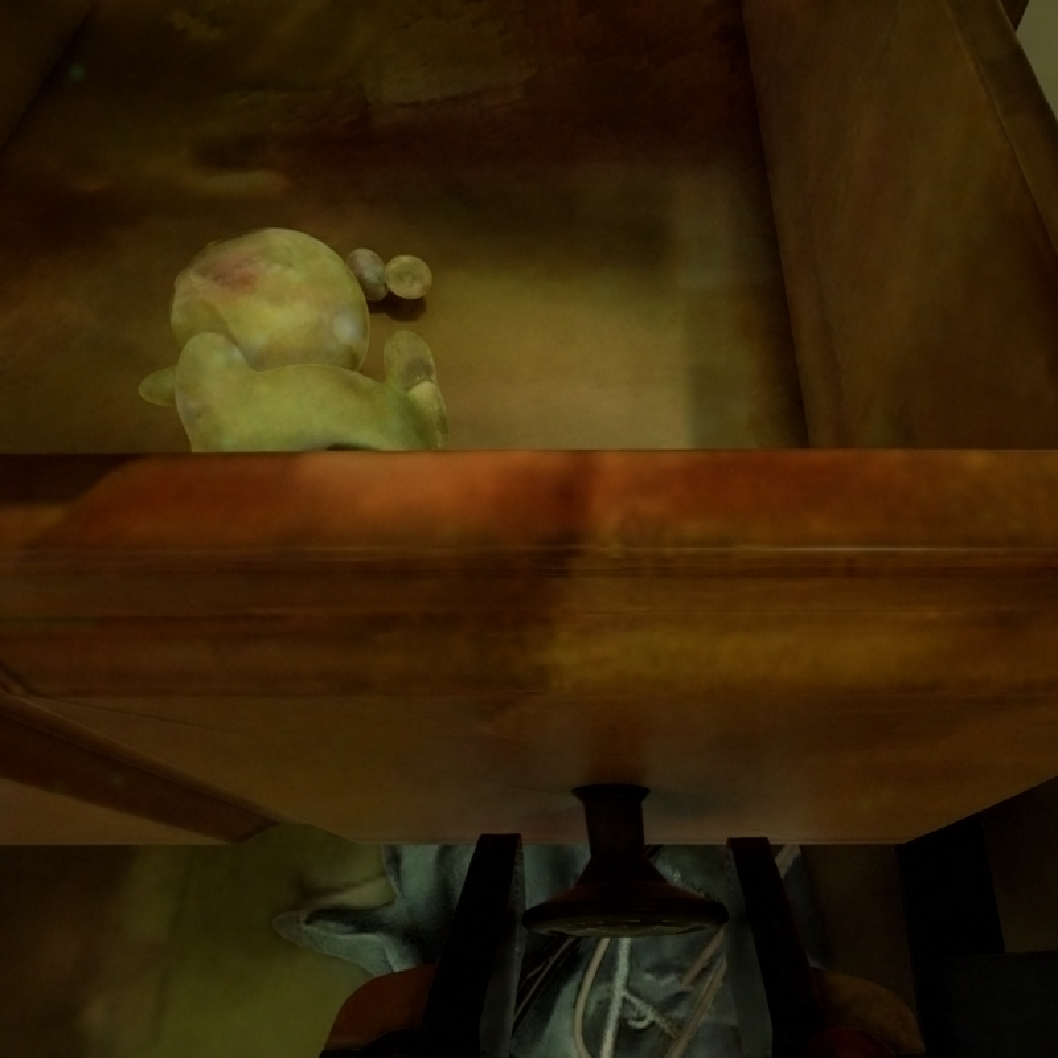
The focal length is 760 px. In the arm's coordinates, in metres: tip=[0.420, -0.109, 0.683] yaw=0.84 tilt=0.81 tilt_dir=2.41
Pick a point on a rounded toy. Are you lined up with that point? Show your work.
Rounded toy: pixel (267, 288)
Spot straight below the gripper: (627, 965)
Error right in the picture ~ -0.075 m
Error up in the picture ~ 0.109 m
Picture right, in the arm's axes = (cos(yaw), sin(yaw)) = (cos(0.84), sin(0.84)) = (0.667, 0.745)
Picture up, in the arm's axes = (-sin(yaw), cos(yaw)) = (-0.745, 0.667)
Move = error right * picture right + error up * picture up = -0.075 * (0.667, 0.745) + 0.109 * (-0.745, 0.667) = (-0.131, 0.017) m
New position = tip + move = (0.420, -0.109) + (-0.131, 0.017) = (0.289, -0.092) m
Distance to move = sqrt((-0.131)**2 + 0.017**2) = 0.132 m
Lined up (within 0.02 m)? 0.132 >= 0.02, so no
